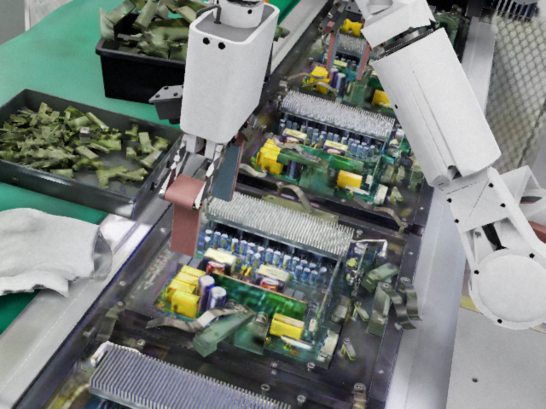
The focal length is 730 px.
dist the white glove @ (31, 259) to the surface at (326, 108) (millimetres)?
=> I'd say 554 millimeters.
When you look at this photo, can you tell me which of the two, the white glove @ (31, 259) or the surface at (284, 134), is positioned farther away from the camera that took it?
=> The farther one is the surface at (284, 134).
What's the camera depth reading for the surface at (153, 348) (millimetres)?
=> Its depth is about 740 millimeters.
